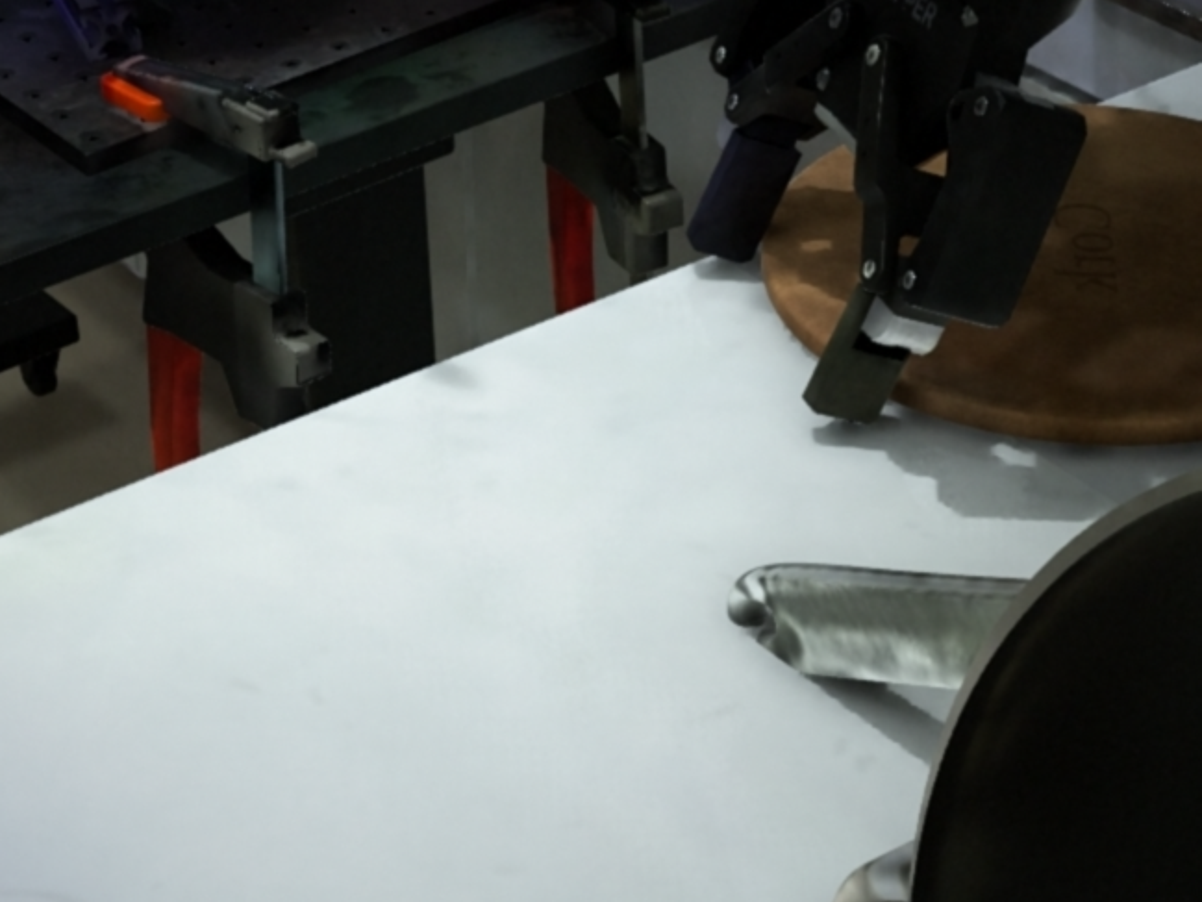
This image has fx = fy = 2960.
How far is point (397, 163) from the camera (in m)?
1.379
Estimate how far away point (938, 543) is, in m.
0.749
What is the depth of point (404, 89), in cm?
129.7
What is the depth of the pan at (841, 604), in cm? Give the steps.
Actual span ≈ 2.6 cm
Opposite edges: (871, 679), (880, 568)
Span in the image = √((880 - 871)² + (679 - 568)²) = 111 px
Distance from the camera = focal length × actual span / span in the image = 2960 × 2.6 / 111 = 69.3 cm
